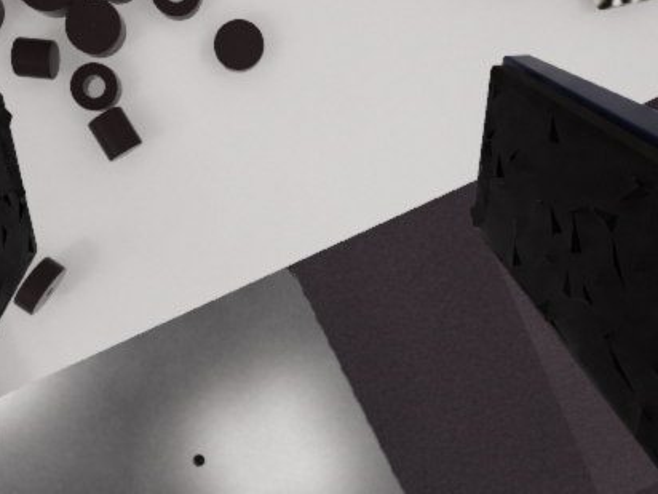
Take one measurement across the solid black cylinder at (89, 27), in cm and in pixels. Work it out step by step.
Physical span ~ 2.3 cm
Opposite edges: (65, 27), (126, 27)
Span in the image = 126 - 65 = 61 px
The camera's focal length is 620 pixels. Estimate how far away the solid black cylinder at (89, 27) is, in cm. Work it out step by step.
Distance from the camera = focal length * physical span / span in the image = 620 * 2.3 / 61 = 23.4 cm
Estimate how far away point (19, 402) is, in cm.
62.9
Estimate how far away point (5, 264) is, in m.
0.083
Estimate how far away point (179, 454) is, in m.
0.633
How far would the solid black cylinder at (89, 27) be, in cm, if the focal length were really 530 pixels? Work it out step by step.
Distance from the camera = focal length * physical span / span in the image = 530 * 2.3 / 61 = 20.0 cm
